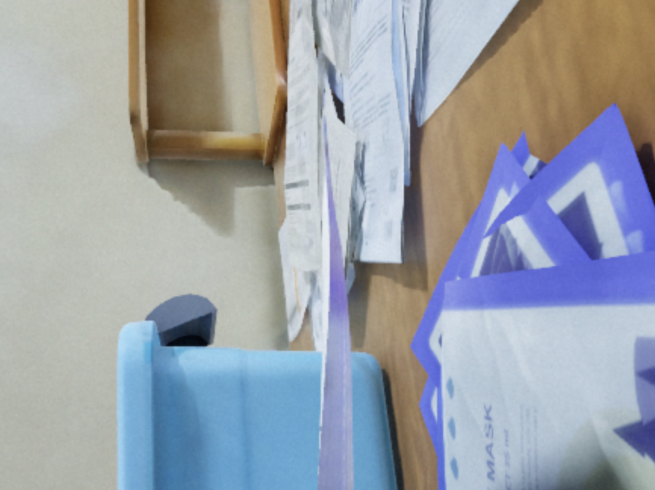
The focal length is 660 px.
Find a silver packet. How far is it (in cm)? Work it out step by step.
Position in the image: (300, 50)
Edges: (298, 10), (304, 270)
Size in the image = √((304 − 298)² + (270 − 10)²) = 260 px
True size ≈ 17.3 cm
Depth = focal length × true size ÷ size in the image = 660 × 17.3 ÷ 260 = 43.9 cm
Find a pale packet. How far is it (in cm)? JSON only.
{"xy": [378, 167], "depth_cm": 31.4}
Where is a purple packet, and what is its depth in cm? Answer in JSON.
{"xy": [542, 248], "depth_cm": 17.0}
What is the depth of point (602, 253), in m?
0.150
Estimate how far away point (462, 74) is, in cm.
23.7
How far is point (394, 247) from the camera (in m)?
0.291
